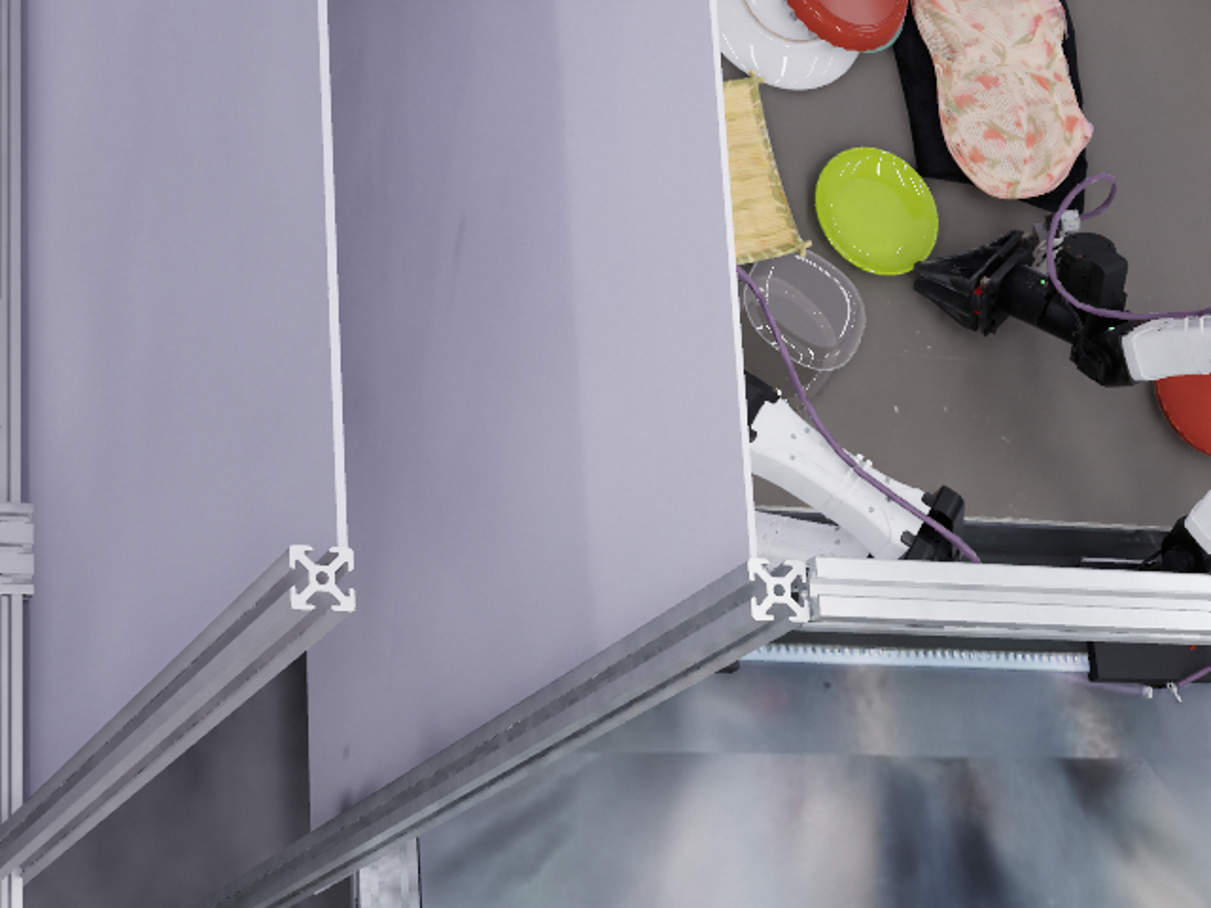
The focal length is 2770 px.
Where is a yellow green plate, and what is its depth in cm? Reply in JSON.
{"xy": [882, 210], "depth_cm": 308.9}
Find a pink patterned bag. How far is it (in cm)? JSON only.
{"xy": [1015, 152], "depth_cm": 314.0}
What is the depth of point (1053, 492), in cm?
306.8
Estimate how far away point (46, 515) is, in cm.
255.6
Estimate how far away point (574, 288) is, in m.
2.17
